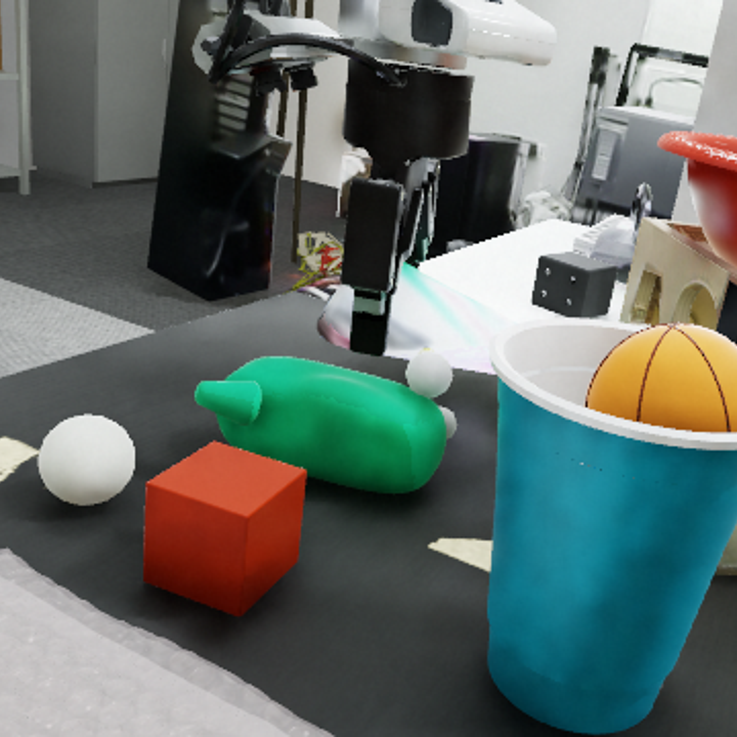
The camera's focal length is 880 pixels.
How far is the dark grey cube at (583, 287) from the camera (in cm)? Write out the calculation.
True size: about 9.8 cm
Opposite edges: (534, 276), (611, 294)
Size in pixels = sqrt((611 - 534)^2 + (294 - 276)^2) = 79 px
Distance from the camera = focal length * true size / size in pixels = 880 * 9.8 / 79 = 109.2 cm
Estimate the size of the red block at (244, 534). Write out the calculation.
True size: about 6.5 cm
Opposite edges: (145, 503), (298, 551)
Size in pixels = sqrt((298 - 145)^2 + (551 - 503)^2) = 160 px
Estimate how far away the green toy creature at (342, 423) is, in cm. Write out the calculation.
True size: about 11.5 cm
Opposite edges: (222, 431), (454, 417)
Size in pixels = sqrt((454 - 222)^2 + (431 - 417)^2) = 232 px
Distance from the camera = focal length * true size / size in pixels = 880 * 11.5 / 232 = 43.6 cm
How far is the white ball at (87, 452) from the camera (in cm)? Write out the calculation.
True size: about 3.8 cm
Opposite edges: (87, 416), (87, 505)
Size in pixels = 505 - 416 = 89 px
Distance from the camera = focal length * true size / size in pixels = 880 * 3.8 / 89 = 37.6 cm
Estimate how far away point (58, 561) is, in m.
0.344
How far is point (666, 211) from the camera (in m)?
1.766
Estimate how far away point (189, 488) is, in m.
0.325
